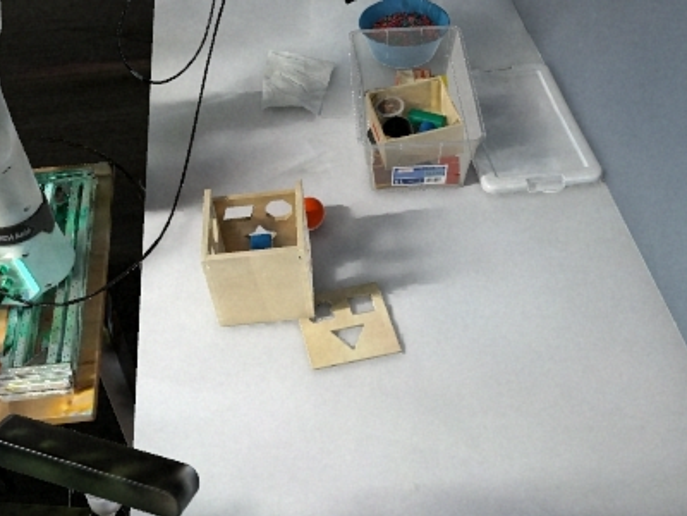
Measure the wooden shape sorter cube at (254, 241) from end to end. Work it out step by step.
True size ≈ 18.8 cm
Edge pixels: (249, 193), (263, 323)
Size in pixels = √((263 − 249)² + (323 − 193)²) = 131 px
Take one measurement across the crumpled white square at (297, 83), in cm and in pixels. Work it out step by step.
True size ≈ 12.5 cm
Edge pixels: (263, 79), (326, 87)
Size in pixels = √((326 − 263)² + (87 − 79)²) = 64 px
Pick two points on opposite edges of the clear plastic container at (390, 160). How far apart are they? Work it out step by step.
True size ≈ 20.2 cm
Edge pixels: (353, 112), (479, 104)
Size in pixels = √((479 − 353)² + (112 − 104)²) = 126 px
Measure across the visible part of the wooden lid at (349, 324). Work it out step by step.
True size ≈ 12.8 cm
Edge pixels: (302, 334), (389, 316)
Size in pixels = √((389 − 302)² + (334 − 316)²) = 89 px
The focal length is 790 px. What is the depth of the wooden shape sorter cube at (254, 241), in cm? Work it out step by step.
Depth = focal length × true size ÷ size in pixels = 790 × 18.8 ÷ 131 = 113.4 cm
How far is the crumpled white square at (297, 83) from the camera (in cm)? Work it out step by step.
Depth = focal length × true size ÷ size in pixels = 790 × 12.5 ÷ 64 = 154.3 cm
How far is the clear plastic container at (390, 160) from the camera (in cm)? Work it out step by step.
Depth = focal length × true size ÷ size in pixels = 790 × 20.2 ÷ 126 = 126.7 cm
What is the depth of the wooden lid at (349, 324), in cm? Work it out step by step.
Depth = focal length × true size ÷ size in pixels = 790 × 12.8 ÷ 89 = 113.6 cm
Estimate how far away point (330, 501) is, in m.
0.97
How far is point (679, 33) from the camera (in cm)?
102.6
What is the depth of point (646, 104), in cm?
113.5
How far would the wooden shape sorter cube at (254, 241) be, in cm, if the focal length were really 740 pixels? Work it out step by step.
Depth = focal length × true size ÷ size in pixels = 740 × 18.8 ÷ 131 = 106.2 cm
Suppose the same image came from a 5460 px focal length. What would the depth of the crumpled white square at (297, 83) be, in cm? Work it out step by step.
Depth = focal length × true size ÷ size in pixels = 5460 × 12.5 ÷ 64 = 1066.4 cm
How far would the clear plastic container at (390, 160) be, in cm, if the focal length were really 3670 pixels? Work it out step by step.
Depth = focal length × true size ÷ size in pixels = 3670 × 20.2 ÷ 126 = 588.4 cm
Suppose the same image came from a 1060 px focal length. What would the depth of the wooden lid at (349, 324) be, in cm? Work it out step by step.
Depth = focal length × true size ÷ size in pixels = 1060 × 12.8 ÷ 89 = 152.4 cm
